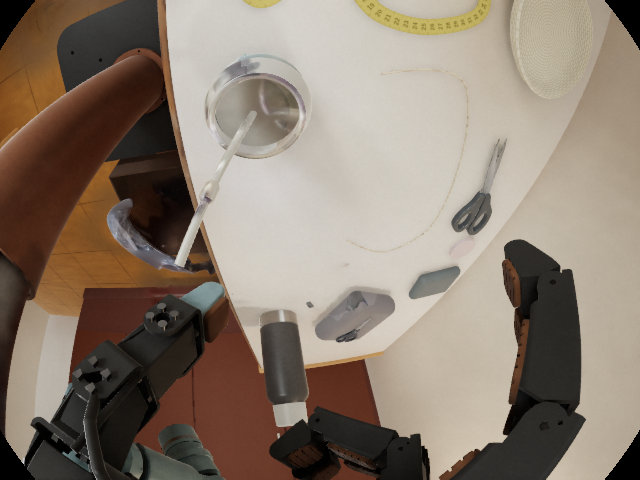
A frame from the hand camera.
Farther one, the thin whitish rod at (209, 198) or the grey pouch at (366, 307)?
the grey pouch
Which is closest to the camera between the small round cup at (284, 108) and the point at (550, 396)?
the point at (550, 396)
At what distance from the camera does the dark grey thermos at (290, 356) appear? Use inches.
20.0 inches
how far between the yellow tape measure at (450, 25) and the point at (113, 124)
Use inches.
19.6 inches
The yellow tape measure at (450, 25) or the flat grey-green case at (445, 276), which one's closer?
the yellow tape measure
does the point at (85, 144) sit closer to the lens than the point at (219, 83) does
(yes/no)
no
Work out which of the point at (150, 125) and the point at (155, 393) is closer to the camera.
the point at (155, 393)
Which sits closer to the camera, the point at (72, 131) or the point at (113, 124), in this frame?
the point at (72, 131)
